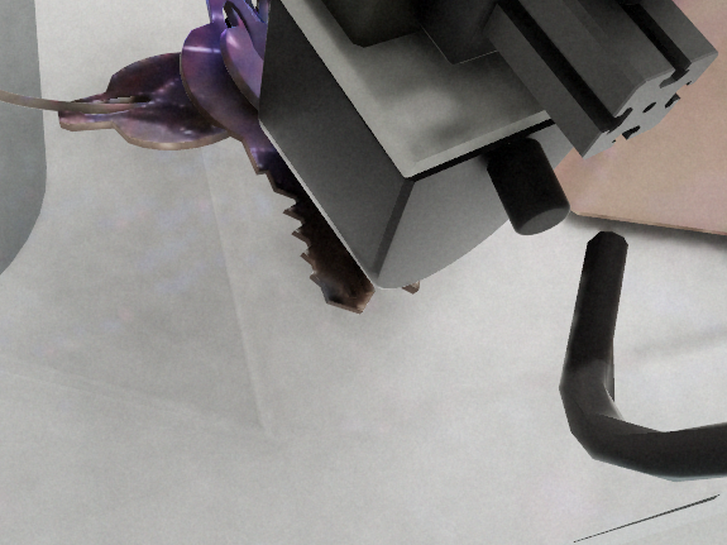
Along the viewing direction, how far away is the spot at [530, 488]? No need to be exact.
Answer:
13cm
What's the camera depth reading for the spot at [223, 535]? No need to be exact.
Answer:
12cm
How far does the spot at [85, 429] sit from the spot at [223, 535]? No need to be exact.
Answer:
3cm
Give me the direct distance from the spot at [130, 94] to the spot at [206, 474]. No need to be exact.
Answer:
6cm
